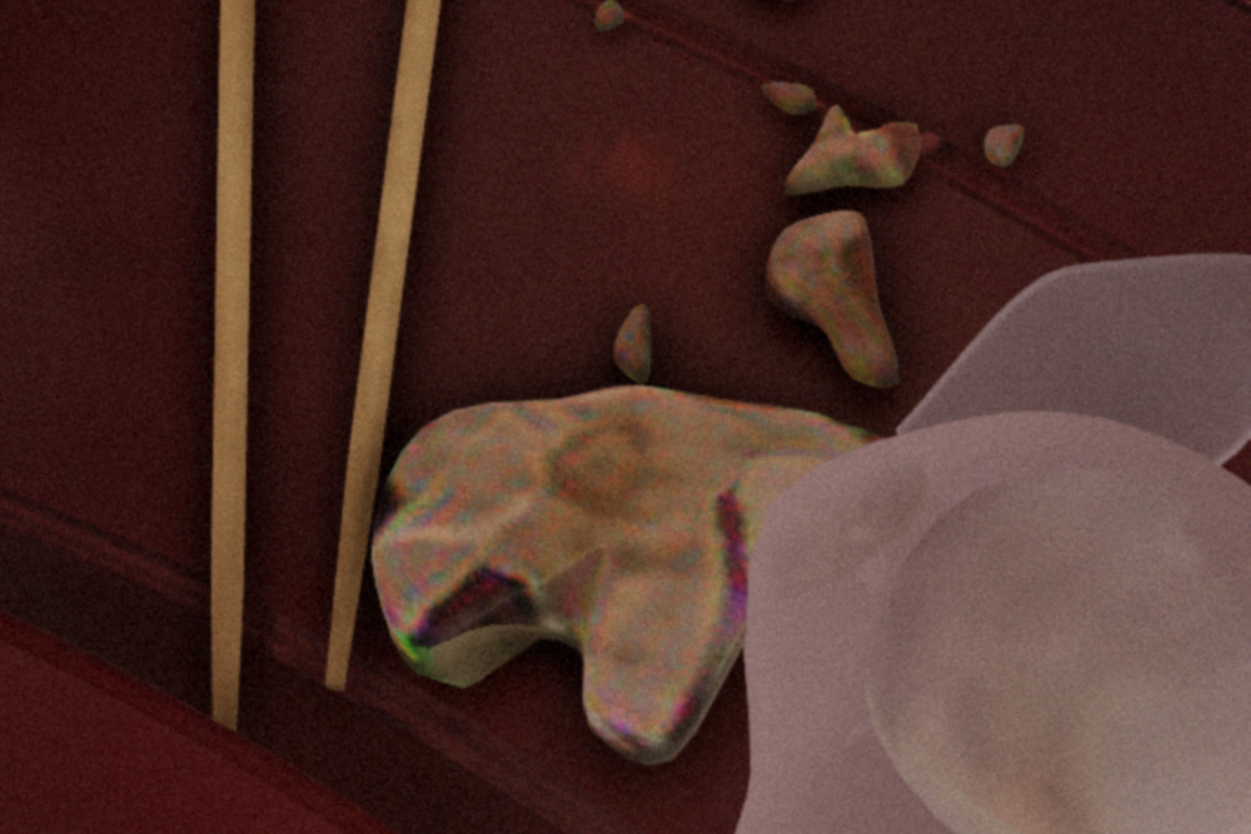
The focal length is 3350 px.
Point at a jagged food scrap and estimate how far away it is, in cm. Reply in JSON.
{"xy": [849, 161], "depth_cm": 65.7}
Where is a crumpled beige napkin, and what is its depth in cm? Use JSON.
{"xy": [610, 483], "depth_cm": 61.4}
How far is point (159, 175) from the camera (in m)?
0.67
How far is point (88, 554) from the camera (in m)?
0.63
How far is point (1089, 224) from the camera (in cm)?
65.7
